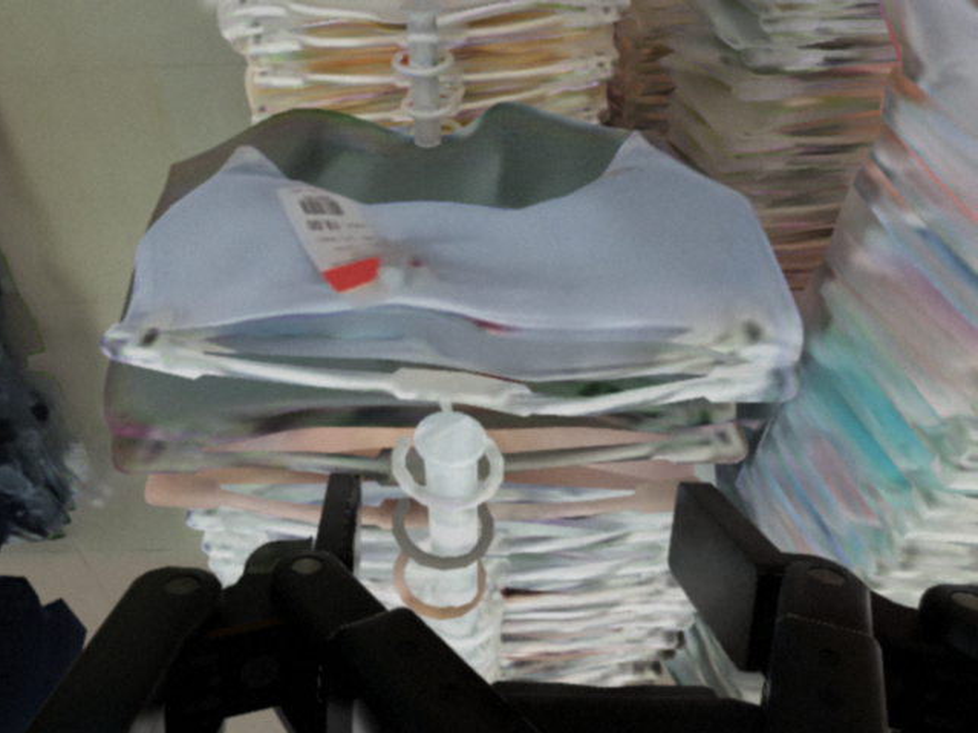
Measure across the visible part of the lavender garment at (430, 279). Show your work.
Physical size ≈ 29.0 cm
Opposite edges: (133, 291), (780, 266)
Apparent size = sqrt((780 - 133)^2 + (291 - 266)^2) = 647 px
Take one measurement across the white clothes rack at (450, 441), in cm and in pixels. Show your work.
Physical size ≈ 3.1 cm
Opposite edges: (449, 412), (449, 497)
Apparent size = 497 - 412 = 85 px
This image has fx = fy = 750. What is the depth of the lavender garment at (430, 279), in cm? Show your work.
Distance = focal length * physical size / apparent size = 750 * 29.0 / 647 = 33.6 cm
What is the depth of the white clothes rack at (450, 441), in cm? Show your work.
Distance = focal length * physical size / apparent size = 750 * 3.1 / 85 = 27.4 cm
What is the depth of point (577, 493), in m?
0.404
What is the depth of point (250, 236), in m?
0.350
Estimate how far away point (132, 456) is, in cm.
32.8
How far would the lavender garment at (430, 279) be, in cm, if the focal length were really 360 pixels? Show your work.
Distance = focal length * physical size / apparent size = 360 * 29.0 / 647 = 16.1 cm
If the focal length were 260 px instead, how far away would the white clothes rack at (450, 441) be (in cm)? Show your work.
Distance = focal length * physical size / apparent size = 260 * 3.1 / 85 = 9.5 cm
